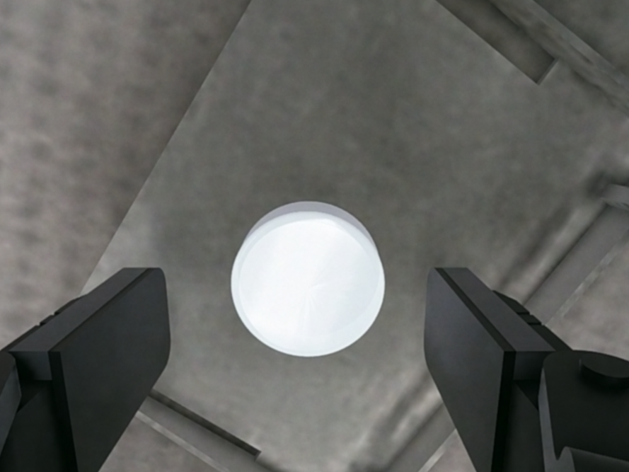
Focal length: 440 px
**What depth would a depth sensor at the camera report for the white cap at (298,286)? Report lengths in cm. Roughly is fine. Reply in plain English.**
Seen from the camera, the white cap at (298,286) lies at a depth of 10 cm.

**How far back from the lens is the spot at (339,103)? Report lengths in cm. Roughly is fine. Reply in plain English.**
The spot at (339,103) has a depth from the camera of 11 cm.

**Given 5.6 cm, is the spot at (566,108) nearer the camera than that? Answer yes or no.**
No.

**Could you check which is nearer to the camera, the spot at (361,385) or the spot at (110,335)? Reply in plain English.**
From the camera's viewpoint, the closer of the spot at (361,385) and the spot at (110,335) is the spot at (110,335).

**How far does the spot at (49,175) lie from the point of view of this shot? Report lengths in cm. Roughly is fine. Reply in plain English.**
Relative to the camera, the spot at (49,175) sits at a depth of 11 cm.

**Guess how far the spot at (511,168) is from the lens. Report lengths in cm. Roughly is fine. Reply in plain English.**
The camera sees the spot at (511,168) at a depth of 11 cm.

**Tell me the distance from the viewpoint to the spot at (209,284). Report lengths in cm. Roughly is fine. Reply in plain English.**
The camera is separated from the spot at (209,284) by 12 cm.

